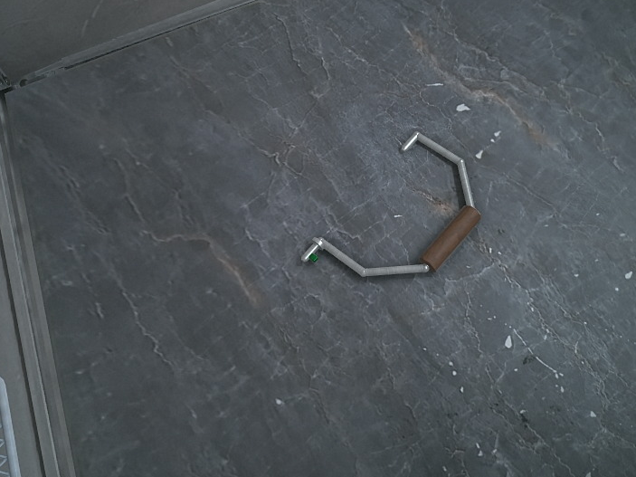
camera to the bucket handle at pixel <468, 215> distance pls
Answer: ~0.687 m
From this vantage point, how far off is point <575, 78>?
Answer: ~0.741 m
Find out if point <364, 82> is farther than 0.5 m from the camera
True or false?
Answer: true
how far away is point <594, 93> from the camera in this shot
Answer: ~0.732 m
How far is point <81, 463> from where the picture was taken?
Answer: ~0.672 m
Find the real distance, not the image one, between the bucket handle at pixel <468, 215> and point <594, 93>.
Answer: ~0.161 m
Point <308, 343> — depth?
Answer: ~0.681 m
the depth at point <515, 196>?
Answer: ~0.704 m
